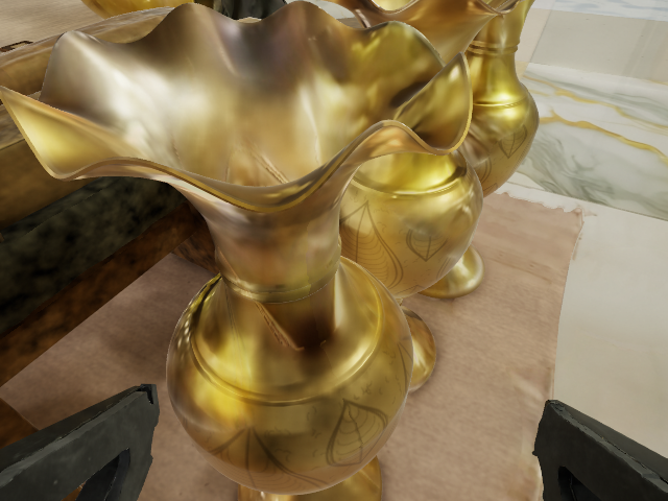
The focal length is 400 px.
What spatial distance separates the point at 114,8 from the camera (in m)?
1.097

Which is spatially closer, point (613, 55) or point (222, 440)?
point (222, 440)

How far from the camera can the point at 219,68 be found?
0.461 feet

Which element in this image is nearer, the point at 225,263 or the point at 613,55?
the point at 225,263

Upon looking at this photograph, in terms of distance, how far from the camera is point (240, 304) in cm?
14.7

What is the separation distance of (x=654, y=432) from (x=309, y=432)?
377 mm

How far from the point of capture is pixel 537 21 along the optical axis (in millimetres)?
1340

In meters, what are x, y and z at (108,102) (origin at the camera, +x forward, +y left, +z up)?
(0.115, 0.064, 0.042)

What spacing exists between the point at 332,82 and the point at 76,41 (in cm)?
7.7

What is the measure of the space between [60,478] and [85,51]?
11.0 centimetres

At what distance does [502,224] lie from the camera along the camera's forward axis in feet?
1.870

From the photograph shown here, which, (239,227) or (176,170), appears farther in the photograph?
(239,227)

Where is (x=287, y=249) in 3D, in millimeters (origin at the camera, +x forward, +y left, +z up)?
(124, 14, 0)

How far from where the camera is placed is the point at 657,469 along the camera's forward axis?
0.062m

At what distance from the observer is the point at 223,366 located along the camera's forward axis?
0.156 meters

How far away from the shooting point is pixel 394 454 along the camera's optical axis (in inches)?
13.66

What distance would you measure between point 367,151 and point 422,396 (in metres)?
0.349
